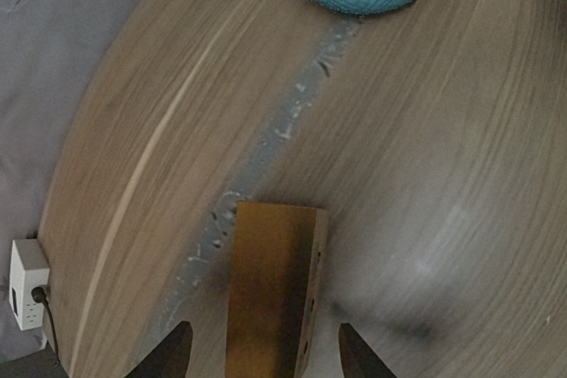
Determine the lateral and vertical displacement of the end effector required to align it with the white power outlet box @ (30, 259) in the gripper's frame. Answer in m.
left by 0.335, down by 0.076
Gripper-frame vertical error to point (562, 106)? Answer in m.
up by 0.123
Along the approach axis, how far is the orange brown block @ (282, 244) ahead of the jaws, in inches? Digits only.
0.8
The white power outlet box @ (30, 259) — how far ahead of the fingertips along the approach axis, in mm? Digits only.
123
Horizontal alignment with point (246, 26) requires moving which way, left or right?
left
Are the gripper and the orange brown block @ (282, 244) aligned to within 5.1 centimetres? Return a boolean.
True
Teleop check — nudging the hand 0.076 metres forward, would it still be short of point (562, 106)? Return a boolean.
False
